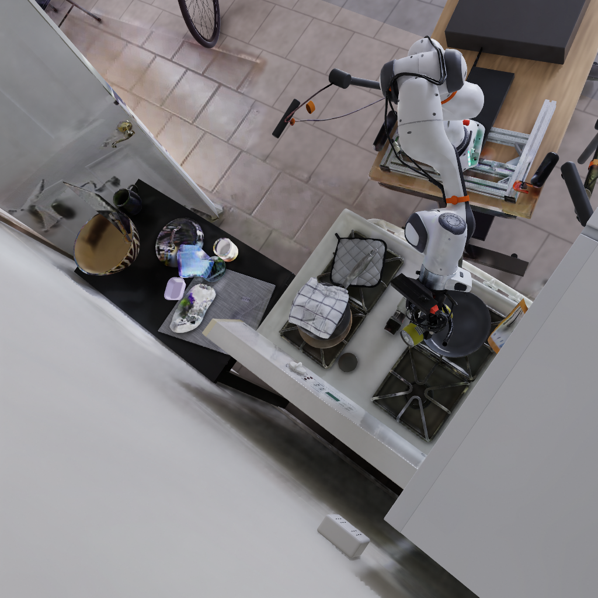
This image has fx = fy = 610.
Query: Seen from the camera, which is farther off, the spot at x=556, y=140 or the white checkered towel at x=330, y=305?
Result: the spot at x=556, y=140
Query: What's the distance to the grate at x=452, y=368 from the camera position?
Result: 1.80 m
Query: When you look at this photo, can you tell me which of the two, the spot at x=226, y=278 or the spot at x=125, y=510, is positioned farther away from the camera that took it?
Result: the spot at x=226, y=278
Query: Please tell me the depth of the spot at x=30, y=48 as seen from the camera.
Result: 2.17 m
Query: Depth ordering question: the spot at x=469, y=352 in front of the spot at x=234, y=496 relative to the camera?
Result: no
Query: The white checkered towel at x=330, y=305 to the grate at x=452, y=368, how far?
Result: 0.41 m
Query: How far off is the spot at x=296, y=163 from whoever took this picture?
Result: 3.33 m
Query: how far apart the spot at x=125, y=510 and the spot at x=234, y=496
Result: 0.38 m
